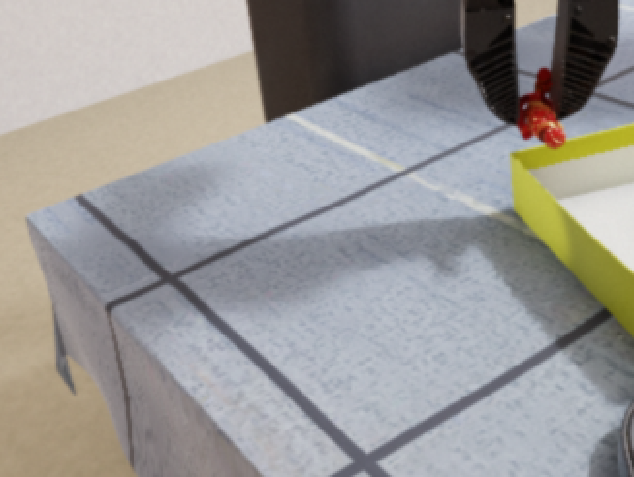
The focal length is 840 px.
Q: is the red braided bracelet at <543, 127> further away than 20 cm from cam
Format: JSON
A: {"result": true}
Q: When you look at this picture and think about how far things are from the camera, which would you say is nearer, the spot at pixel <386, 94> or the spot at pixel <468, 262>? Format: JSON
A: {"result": "spot at pixel <468, 262>"}
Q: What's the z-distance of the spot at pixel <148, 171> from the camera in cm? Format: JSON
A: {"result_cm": 54.9}
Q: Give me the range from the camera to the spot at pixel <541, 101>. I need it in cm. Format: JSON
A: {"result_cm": 42.3}
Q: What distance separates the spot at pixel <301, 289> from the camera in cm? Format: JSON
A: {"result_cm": 41.4}
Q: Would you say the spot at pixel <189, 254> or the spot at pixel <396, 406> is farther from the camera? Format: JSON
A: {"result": "spot at pixel <189, 254>"}
